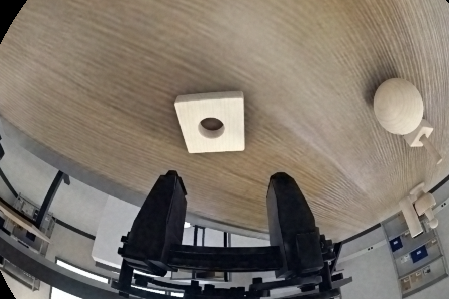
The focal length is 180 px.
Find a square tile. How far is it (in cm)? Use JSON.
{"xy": [200, 106], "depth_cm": 10.5}
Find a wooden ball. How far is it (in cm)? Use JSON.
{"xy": [397, 118], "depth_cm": 8.1}
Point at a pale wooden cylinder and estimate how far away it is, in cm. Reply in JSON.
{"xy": [409, 206], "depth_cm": 25.1}
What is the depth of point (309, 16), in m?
0.07
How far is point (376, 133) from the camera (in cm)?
13.6
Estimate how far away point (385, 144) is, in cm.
14.7
